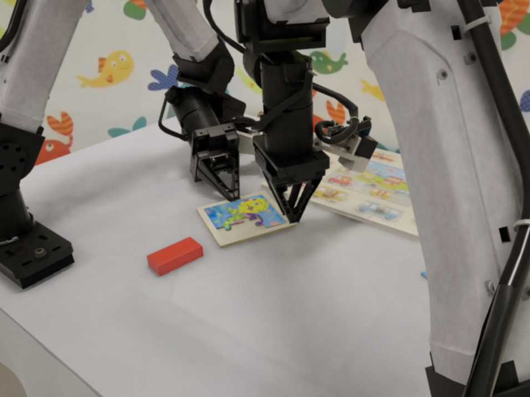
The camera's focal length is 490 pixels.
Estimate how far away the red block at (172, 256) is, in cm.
57.0
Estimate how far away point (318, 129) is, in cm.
56.3
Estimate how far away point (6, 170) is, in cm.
54.9
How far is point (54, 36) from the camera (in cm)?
56.0
